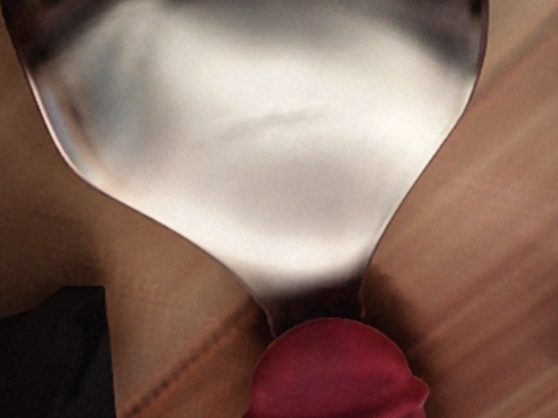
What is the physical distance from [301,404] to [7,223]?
31 mm

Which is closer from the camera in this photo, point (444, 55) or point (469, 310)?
point (444, 55)

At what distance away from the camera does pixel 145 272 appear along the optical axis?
9.6 cm

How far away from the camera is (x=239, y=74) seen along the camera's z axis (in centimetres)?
7.9

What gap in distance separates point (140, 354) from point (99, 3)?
43 mm

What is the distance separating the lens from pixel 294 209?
0.087 meters

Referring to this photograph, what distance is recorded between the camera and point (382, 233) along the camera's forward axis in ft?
0.292

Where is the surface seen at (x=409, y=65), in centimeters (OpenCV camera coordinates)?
(1.0, -1.1, 7.9)

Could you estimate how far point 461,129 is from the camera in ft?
0.277

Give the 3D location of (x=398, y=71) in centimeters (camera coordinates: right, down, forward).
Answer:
(0.9, -1.1, 7.9)

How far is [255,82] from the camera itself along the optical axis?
79mm

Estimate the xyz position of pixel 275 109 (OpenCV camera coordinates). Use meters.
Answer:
(0.000, -0.008, 0.081)

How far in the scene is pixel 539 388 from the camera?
0.107 m

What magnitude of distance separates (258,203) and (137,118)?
0.043 ft

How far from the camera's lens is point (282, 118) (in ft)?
0.268

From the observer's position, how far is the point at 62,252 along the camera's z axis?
0.309ft

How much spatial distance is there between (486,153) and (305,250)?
0.017 meters

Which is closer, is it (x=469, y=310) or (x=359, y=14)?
(x=359, y=14)

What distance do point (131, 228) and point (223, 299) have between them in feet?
0.040

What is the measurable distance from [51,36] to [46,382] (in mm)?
26
